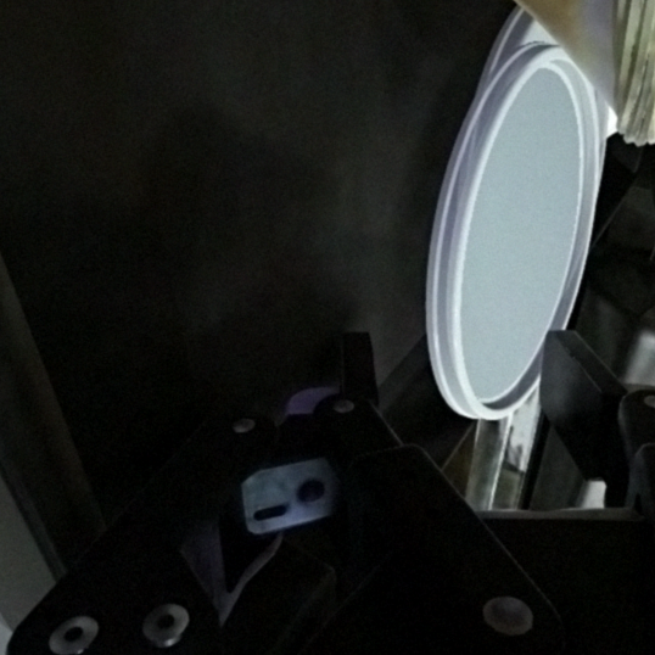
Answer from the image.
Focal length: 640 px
Q1. Please report the distance between the lens and the round plastic disc at pixel column 526, row 266.
(1) 0.153 m
(2) 0.219 m
A1. 2

Q2. Find the distance between the spot at pixel column 59, row 600 and the camera.
(1) 0.052 m
(2) 0.079 m
A2. 2

Q3. camera to the spot at pixel column 48, row 223 distance pls
(1) 0.022 m
(2) 0.043 m
(3) 0.084 m
(4) 0.012 m
A3. 3

Q4. How much farther than the spot at pixel column 382, row 576 is the spot at pixel column 139, row 406 from the camera?
(1) 0.074 m
(2) 0.044 m
(3) 0.026 m
A4. 3

Q5. The spot at pixel column 274, row 42 and the round plastic disc at pixel column 526, row 266: distance?
(1) 0.049 m
(2) 0.228 m
(3) 0.082 m
(4) 0.137 m
A5. 4

Q6. Compare the spot at pixel column 632, row 150 with the spot at pixel column 151, row 191: which one is closer to the camera?
(1) the spot at pixel column 151, row 191
(2) the spot at pixel column 632, row 150
A6. 1

Q7. In this picture, how far from the camera is the spot at pixel column 274, row 42?
(1) 0.190 m
(2) 0.109 m
A7. 2

Q8. What's the spatial distance between the spot at pixel column 139, row 406 and the spot at pixel column 382, row 576?
(1) 0.051 m
(2) 0.080 m
A8. 1

